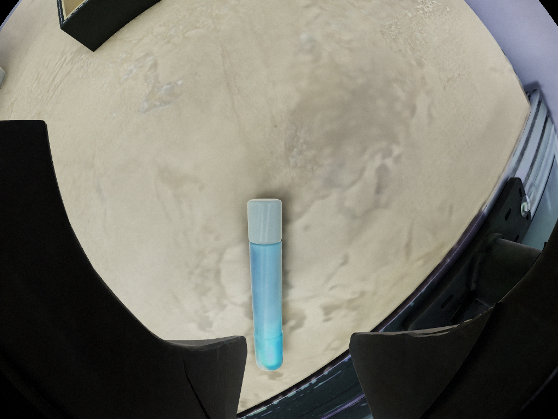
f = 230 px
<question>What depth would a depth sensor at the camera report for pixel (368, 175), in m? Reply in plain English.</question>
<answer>Looking through the camera, pixel (368, 175) is about 0.149 metres away.</answer>
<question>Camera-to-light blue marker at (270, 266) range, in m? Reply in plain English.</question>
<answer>The light blue marker at (270, 266) lies at roughly 0.131 metres from the camera.</answer>
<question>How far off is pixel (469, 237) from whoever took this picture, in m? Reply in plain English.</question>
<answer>Pixel (469, 237) is at a depth of 0.157 metres.</answer>
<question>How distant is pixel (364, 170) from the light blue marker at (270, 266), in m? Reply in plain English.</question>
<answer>Measured in 3D, the distance from the light blue marker at (270, 266) to pixel (364, 170) is 0.089 metres.</answer>
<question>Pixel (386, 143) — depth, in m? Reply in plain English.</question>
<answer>Relative to the camera, pixel (386, 143) sits at a depth of 0.147 metres.</answer>
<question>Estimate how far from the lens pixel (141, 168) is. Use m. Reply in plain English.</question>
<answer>From the lens, pixel (141, 168) is about 0.139 metres away.</answer>
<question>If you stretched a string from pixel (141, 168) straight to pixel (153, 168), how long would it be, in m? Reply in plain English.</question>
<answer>The actual distance between pixel (141, 168) and pixel (153, 168) is close to 0.010 metres.</answer>
